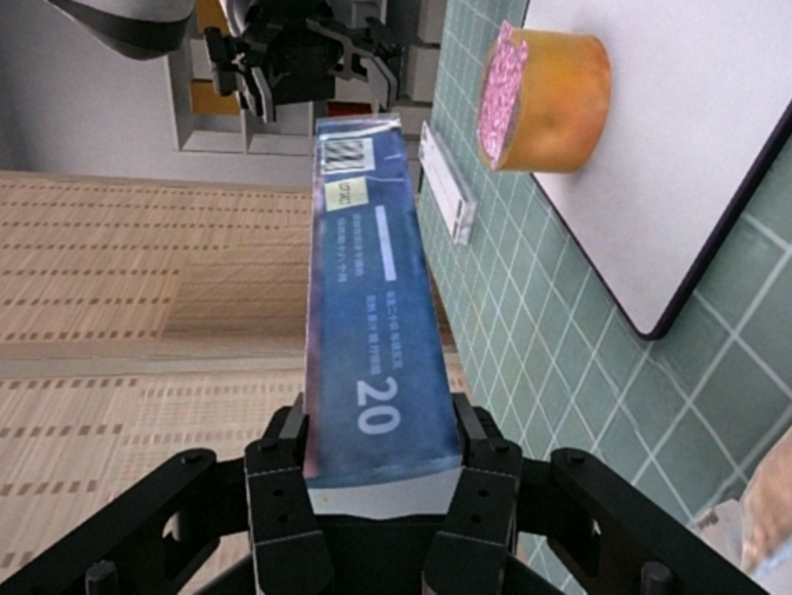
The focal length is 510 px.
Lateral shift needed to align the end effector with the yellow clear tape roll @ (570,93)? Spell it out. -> Right: eleven centimetres
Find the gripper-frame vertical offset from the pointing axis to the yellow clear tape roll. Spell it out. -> Up: fourteen centimetres
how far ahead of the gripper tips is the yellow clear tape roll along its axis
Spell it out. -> Sixteen centimetres
